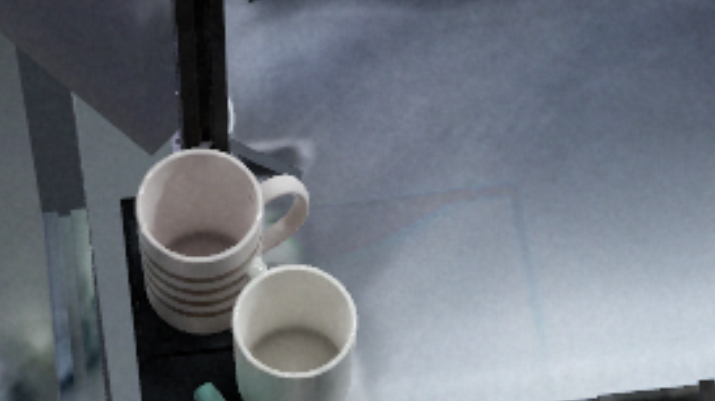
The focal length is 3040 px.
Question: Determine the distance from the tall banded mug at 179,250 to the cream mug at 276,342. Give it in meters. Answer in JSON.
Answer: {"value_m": 0.09}

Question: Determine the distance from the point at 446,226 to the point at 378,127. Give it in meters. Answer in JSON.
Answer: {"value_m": 0.09}

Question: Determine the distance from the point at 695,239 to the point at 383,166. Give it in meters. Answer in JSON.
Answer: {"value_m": 0.21}

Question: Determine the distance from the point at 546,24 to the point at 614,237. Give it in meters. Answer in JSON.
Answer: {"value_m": 0.17}

